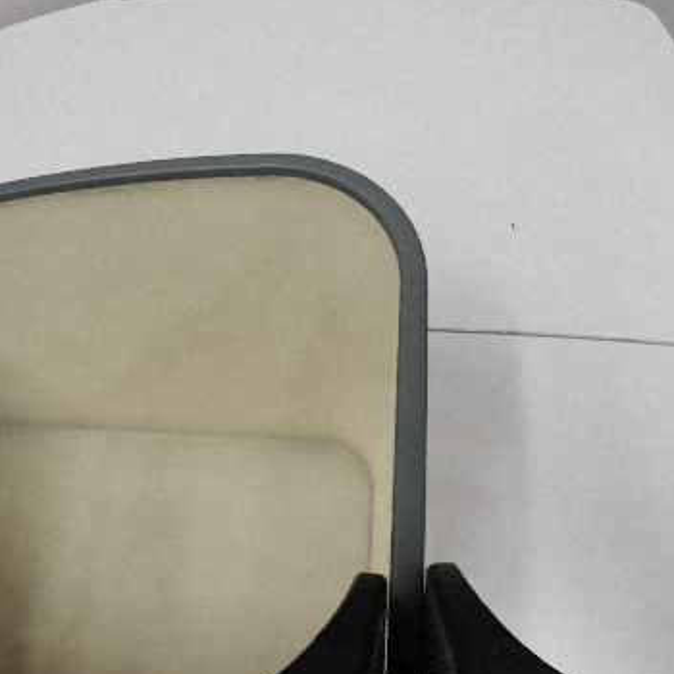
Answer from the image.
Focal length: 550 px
- What depth does the camera see the spot at pixel (x=83, y=661) at? Round it.
- 27 centimetres
- What depth does the camera see the spot at pixel (x=83, y=280) at? Round it.
- 21 centimetres
- What depth does the camera see the spot at pixel (x=644, y=403) at? Round it.
- 33 centimetres
